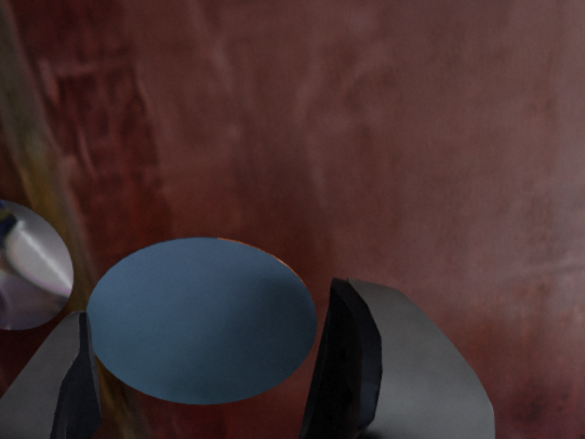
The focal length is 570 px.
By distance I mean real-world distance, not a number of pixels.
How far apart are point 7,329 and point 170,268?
12.5 centimetres

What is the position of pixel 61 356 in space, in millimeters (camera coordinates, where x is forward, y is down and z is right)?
(101, 26, -44)

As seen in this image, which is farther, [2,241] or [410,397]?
[2,241]

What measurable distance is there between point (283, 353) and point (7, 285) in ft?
0.40

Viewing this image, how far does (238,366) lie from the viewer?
133mm

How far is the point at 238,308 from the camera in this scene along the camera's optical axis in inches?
4.84

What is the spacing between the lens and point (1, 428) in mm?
87

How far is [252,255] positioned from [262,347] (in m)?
0.03

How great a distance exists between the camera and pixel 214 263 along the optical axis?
115mm

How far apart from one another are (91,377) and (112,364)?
0.02m

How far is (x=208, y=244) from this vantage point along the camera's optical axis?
0.11 meters

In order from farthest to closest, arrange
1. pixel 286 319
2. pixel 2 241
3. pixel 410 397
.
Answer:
pixel 2 241, pixel 286 319, pixel 410 397

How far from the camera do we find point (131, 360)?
12.8cm

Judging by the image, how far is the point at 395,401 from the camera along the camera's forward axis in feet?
0.27

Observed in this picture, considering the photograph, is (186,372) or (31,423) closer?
(31,423)

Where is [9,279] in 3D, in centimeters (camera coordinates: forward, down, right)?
(19.6, 2.2, -10.4)

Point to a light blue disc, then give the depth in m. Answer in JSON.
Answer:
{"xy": [150, 341], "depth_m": 0.126}

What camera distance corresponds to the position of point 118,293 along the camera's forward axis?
117mm
